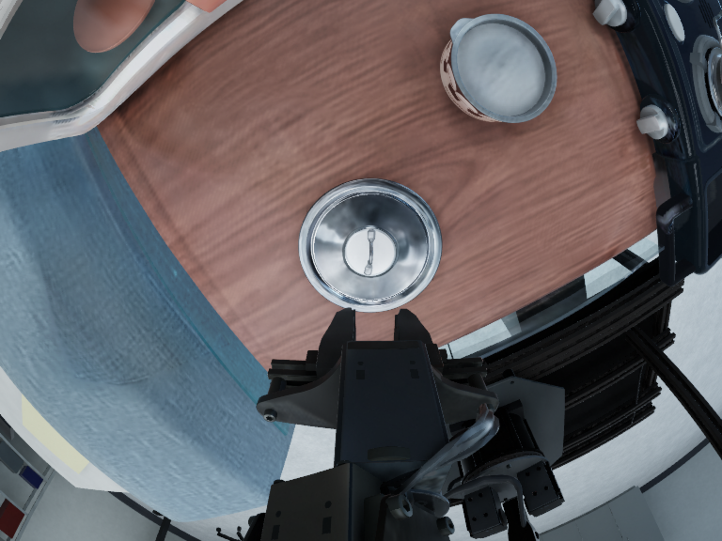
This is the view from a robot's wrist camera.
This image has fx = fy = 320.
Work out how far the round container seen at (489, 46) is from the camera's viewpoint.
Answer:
5.6 in.
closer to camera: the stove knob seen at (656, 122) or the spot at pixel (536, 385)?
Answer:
The stove knob seen at (656, 122).
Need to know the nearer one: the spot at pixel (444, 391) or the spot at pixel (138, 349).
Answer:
The spot at pixel (444, 391).
